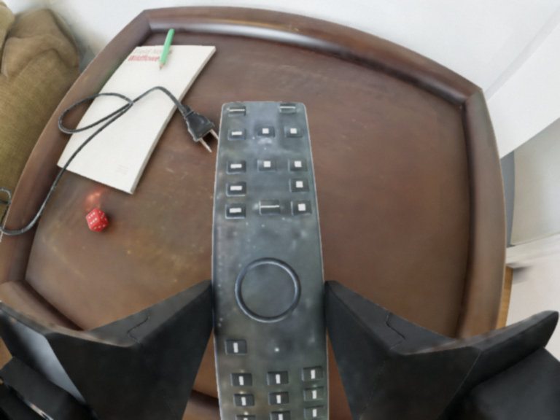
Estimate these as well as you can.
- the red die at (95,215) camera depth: 0.162 meters
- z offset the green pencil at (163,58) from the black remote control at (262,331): 0.135 meters
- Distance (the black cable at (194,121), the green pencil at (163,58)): 0.118 meters
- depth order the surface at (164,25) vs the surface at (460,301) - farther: the surface at (164,25)
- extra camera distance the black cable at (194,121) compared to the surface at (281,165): 0.088 meters
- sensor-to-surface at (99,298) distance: 0.157 meters
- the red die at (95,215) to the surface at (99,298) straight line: 0.072 meters
